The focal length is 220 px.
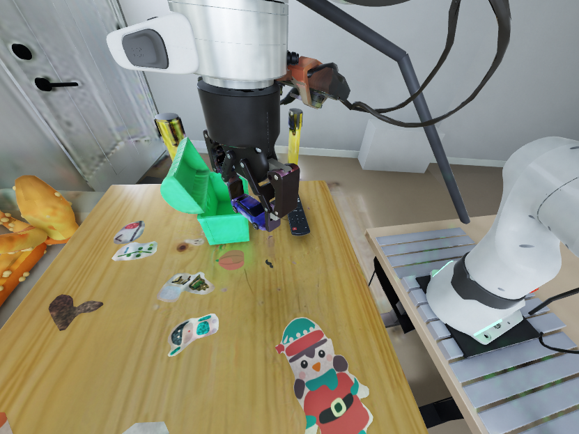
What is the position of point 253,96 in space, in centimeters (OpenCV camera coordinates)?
(-2.8, -10.0, 18.5)

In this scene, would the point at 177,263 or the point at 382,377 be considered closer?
the point at 382,377

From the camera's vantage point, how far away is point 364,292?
1.132 ft

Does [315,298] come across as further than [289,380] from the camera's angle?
Yes

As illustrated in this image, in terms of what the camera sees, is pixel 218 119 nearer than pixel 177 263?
Yes

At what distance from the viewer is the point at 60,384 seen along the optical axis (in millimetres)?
263

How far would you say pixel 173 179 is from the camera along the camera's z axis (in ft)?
1.016

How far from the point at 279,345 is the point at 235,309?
3.25 inches

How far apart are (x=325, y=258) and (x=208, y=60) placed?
32.4cm

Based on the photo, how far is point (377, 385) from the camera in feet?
0.838

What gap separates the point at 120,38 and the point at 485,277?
0.580m

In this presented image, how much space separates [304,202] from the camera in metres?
0.509

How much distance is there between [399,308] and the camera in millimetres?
1112

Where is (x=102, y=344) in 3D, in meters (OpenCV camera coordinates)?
(-0.232, 0.161, 0.293)

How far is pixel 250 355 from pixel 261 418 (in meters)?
0.063

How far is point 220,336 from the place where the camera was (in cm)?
29.8

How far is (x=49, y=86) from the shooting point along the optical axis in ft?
4.466

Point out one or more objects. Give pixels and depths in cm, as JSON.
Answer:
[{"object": "toy car", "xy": [253, 212], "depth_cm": 30.3}]
